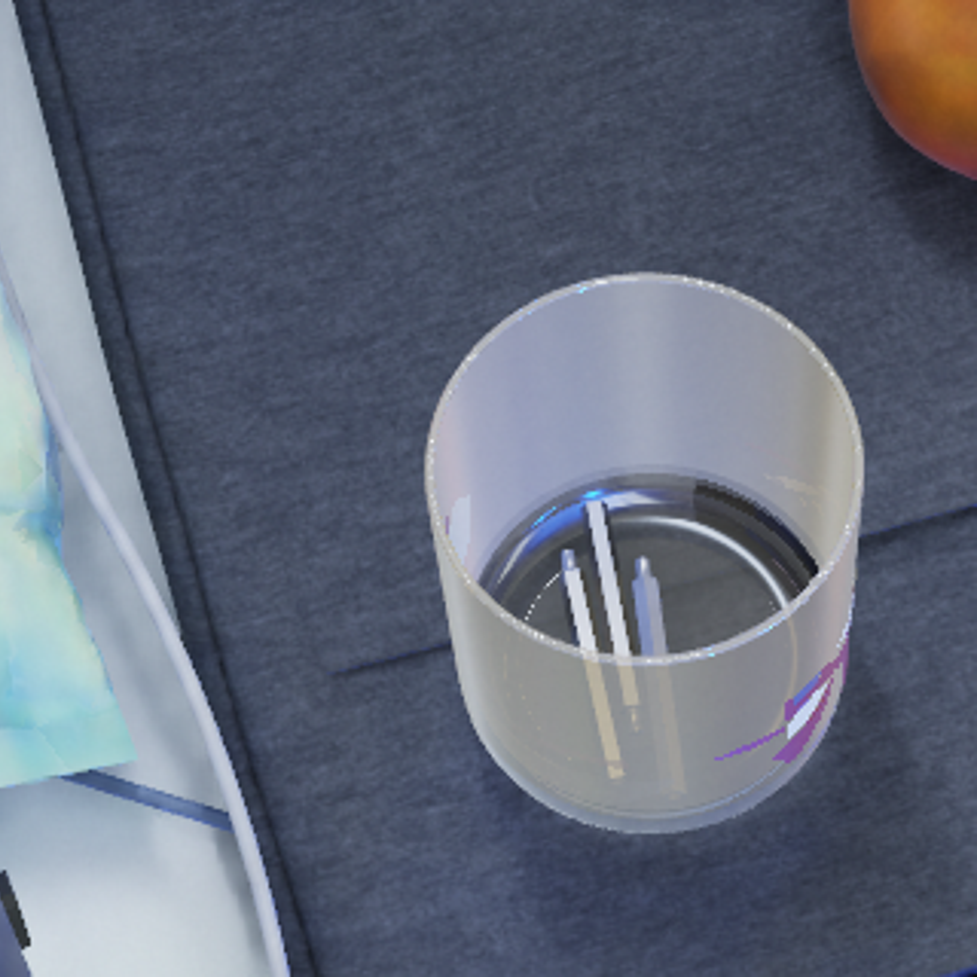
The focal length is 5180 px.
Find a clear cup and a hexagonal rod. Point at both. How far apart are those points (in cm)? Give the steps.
Clear cup: at (630, 383), depth: about 98.8 cm
Hexagonal rod: at (593, 526), depth: about 101.8 cm
Gap across the image: about 2.8 cm
Depth gap = 101.8 - 98.8 = 3.0 cm
Straight-line distance = sqrt(gap across the image^2 + depth gap^2) = sqrt(2.8^2 + 3.0^2) = 4.1 cm
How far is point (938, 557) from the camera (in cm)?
102.2
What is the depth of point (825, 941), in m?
0.982
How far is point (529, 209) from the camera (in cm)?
106.0
